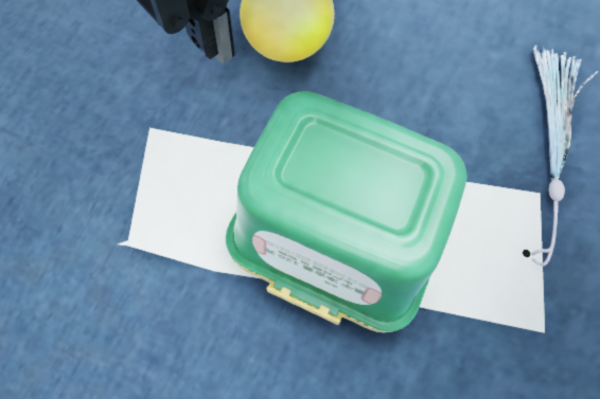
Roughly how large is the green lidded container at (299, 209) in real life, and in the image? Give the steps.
Real size ≈ 7.7 cm
Edge pixels: (244, 167), (443, 253)
Apparent size = √((443 − 244)² + (253 − 167)²) = 217 px
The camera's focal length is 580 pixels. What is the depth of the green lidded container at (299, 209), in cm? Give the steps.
Depth = focal length × real size / apparent size = 580 × 7.7 / 217 = 20.6 cm
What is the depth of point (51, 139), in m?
0.300
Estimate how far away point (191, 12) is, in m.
0.238
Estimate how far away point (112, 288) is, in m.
0.267
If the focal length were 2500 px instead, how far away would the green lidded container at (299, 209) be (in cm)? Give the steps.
Depth = focal length × real size / apparent size = 2500 × 7.7 / 217 = 88.7 cm
